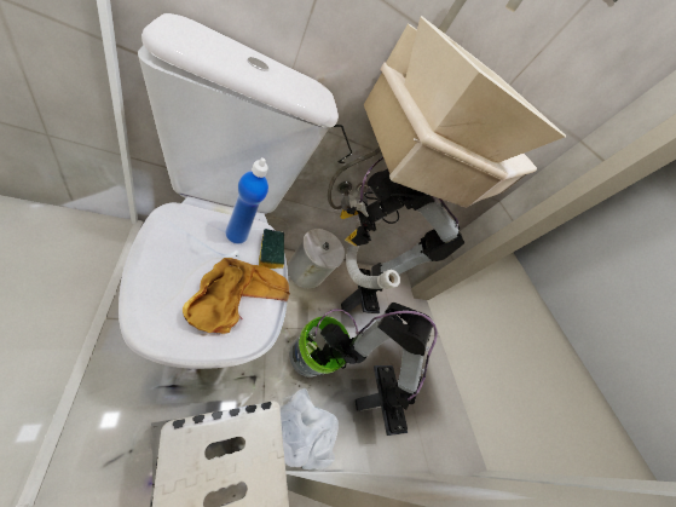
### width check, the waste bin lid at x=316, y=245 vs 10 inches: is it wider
no

